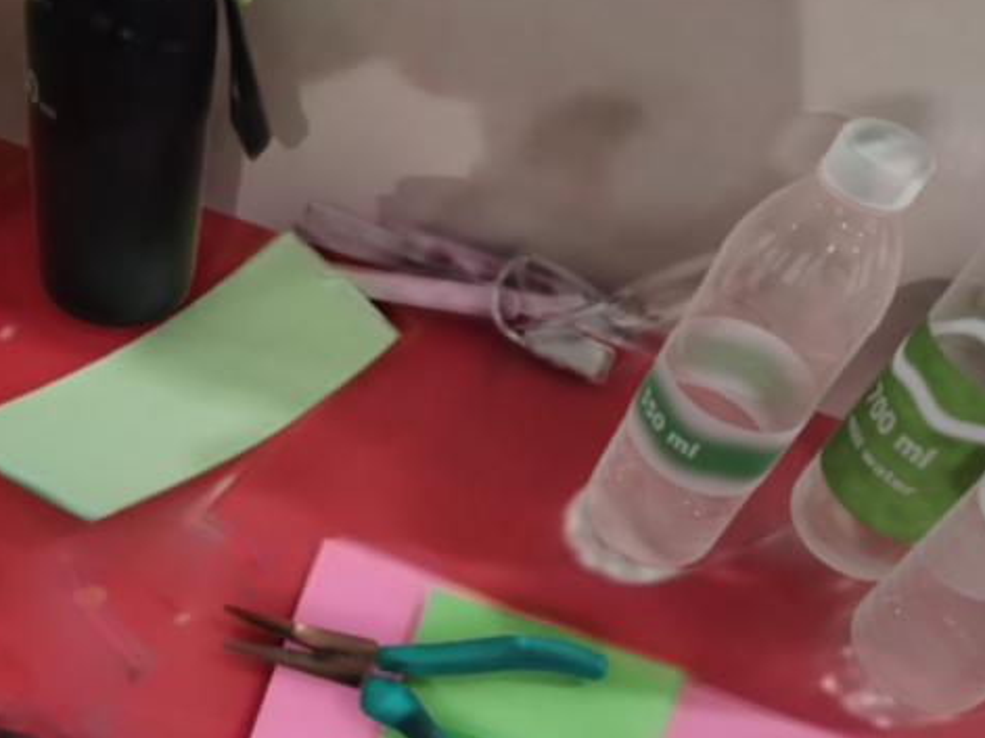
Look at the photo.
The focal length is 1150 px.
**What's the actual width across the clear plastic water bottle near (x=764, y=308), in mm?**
60

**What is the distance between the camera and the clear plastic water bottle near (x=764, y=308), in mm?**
410

